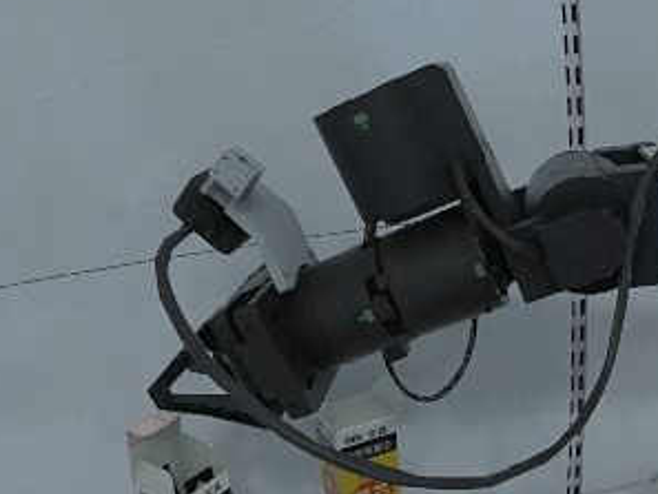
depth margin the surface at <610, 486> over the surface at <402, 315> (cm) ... 30.2
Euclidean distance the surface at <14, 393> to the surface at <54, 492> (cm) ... 11.0
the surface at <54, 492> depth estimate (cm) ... 63.0
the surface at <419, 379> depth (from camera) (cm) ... 60.8
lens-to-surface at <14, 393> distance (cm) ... 59.8
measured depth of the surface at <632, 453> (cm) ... 64.4
